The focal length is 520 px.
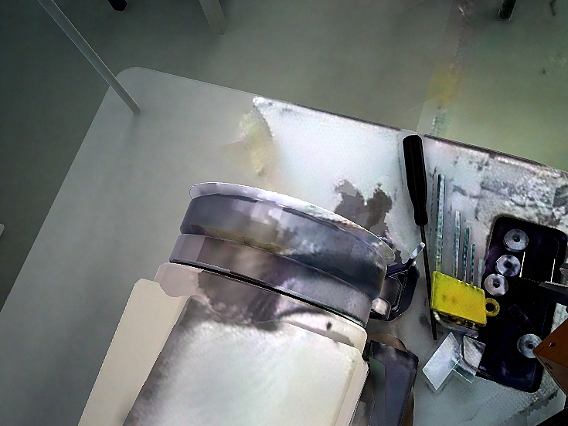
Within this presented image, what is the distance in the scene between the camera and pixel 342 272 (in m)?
0.266

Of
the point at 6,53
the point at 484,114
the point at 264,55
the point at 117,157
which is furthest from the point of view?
the point at 6,53

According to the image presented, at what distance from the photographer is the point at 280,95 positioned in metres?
1.513

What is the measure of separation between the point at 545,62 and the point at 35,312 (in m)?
1.411

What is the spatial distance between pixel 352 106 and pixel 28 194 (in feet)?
3.247

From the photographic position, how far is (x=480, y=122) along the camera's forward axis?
139.1cm

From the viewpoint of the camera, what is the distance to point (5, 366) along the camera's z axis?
1.770 feet

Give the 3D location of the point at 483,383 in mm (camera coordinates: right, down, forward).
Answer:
(181, 155, 465)

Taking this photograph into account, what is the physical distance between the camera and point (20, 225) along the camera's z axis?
4.946 ft

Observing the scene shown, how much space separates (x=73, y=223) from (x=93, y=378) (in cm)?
17.2

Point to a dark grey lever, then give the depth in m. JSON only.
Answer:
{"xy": [399, 383], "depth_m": 0.411}

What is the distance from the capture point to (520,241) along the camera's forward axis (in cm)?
50.4

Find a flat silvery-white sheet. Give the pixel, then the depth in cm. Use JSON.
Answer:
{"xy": [451, 359], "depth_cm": 47.4}

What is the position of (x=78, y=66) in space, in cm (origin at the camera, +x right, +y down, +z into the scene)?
(-66.0, -47.0, 166.1)

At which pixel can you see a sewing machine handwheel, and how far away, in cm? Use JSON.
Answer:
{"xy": [356, 265], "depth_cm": 27.0}

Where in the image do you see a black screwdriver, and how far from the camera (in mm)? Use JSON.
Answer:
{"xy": [409, 152], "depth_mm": 527}

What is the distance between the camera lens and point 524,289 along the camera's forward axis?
19.31 inches

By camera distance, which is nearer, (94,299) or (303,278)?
(303,278)

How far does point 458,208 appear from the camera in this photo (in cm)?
51.9

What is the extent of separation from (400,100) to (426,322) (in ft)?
3.492

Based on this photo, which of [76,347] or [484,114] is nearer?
[76,347]
